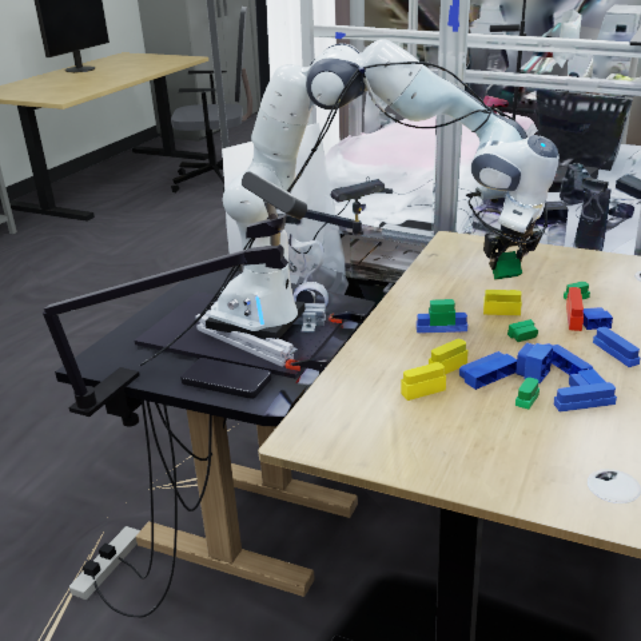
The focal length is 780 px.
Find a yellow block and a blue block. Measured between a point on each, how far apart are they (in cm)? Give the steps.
Yellow block: pixel (498, 302), depth ≈ 198.5 cm
Blue block: pixel (594, 393), depth ≈ 161.7 cm
Difference across the image ≈ 23.8 cm
Depth difference = 198.5 − 161.7 = 36.8 cm
Straight-line distance = √(difference across the image² + depth difference²) = √(23.8² + 36.8²) = 43.8 cm
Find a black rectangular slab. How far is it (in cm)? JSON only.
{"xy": [238, 377], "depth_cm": 182.6}
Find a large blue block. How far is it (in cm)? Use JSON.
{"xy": [478, 370], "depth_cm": 171.4}
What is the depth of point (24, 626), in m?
2.102
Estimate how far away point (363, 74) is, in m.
1.578
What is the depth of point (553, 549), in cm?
230.1
